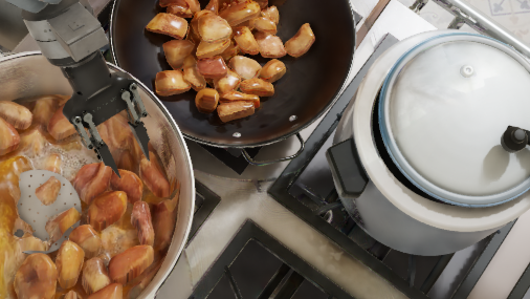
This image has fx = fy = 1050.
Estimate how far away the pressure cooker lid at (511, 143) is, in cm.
135.1
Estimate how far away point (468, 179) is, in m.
1.25
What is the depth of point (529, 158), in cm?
126.8
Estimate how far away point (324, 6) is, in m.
1.49
